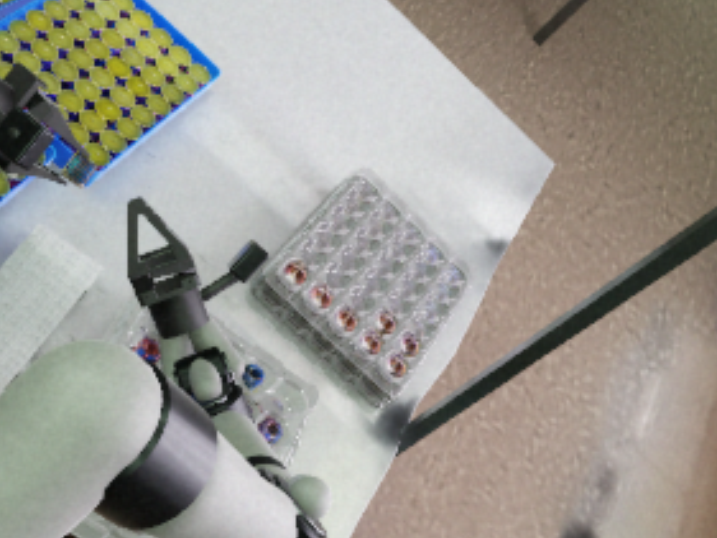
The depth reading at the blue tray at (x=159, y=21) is 159 centimetres.
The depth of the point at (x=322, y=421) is 143 centimetres.
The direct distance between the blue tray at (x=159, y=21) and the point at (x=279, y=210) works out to 32 centimetres.
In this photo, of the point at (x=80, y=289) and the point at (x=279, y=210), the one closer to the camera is the point at (x=80, y=289).
